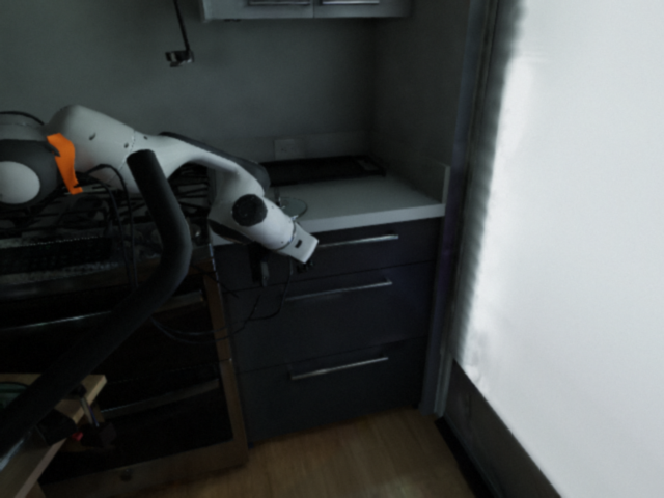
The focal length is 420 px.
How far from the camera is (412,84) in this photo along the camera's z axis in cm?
135.7

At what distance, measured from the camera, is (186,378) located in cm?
122.8

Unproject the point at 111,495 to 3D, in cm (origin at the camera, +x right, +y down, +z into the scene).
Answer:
(-71.8, 80.2, 135.5)

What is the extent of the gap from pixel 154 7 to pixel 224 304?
101.1 cm

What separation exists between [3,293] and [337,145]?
4.008 feet

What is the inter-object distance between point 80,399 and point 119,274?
0.299 metres

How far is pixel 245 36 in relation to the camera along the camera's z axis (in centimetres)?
148.2

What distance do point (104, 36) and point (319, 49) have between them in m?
0.730

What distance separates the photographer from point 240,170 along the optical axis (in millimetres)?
893

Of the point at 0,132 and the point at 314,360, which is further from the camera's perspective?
the point at 314,360

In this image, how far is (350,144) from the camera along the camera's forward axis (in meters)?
1.741

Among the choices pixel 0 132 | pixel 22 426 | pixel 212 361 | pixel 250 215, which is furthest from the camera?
pixel 212 361

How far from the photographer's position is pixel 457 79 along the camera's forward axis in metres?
1.106

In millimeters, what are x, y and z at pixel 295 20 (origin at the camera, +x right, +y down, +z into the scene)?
(-133, -824, 1500)

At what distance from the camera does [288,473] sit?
145.0 centimetres

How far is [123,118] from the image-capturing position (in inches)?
58.92

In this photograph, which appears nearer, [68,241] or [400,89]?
[68,241]
